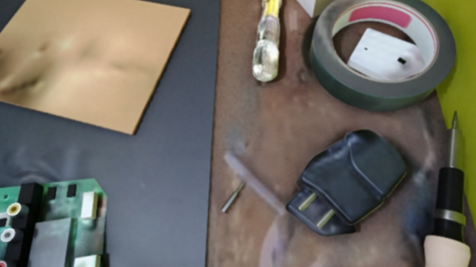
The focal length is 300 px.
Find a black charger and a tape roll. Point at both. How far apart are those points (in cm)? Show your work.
Black charger: at (359, 183), depth ≈ 18.6 cm
Tape roll: at (434, 48), depth ≈ 22.8 cm
Offset across the image ≈ 11.7 cm
Depth offset = 22.8 - 18.6 = 4.2 cm
Total distance = √(offset across the image² + depth offset²) = √(11.7² + 4.2²) = 12.4 cm
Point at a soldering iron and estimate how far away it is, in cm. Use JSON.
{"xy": [447, 253], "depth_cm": 16.5}
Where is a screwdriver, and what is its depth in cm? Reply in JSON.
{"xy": [265, 31], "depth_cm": 24.4}
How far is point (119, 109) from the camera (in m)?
0.233
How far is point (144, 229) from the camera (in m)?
0.198
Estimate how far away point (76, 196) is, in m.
0.207
